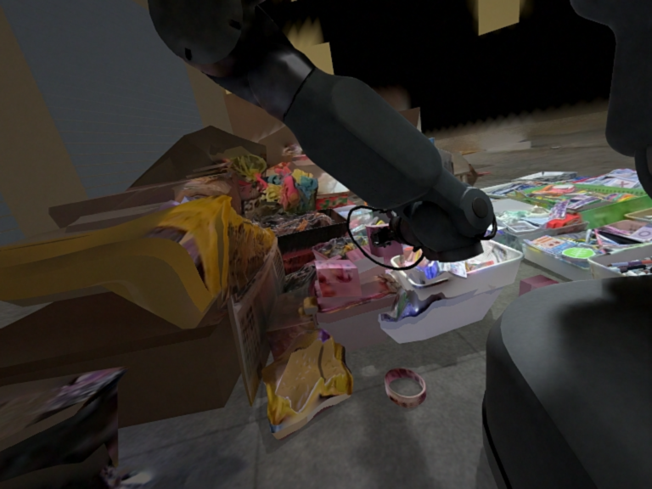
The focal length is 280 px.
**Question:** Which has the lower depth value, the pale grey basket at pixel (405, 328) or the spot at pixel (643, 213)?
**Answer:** the pale grey basket at pixel (405, 328)

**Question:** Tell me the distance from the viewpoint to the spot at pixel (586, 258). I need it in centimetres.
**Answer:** 79.5 centimeters

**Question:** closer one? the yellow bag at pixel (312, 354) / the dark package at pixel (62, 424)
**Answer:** the dark package

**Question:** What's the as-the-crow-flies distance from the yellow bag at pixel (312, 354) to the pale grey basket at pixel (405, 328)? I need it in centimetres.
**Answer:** 22.3 centimeters

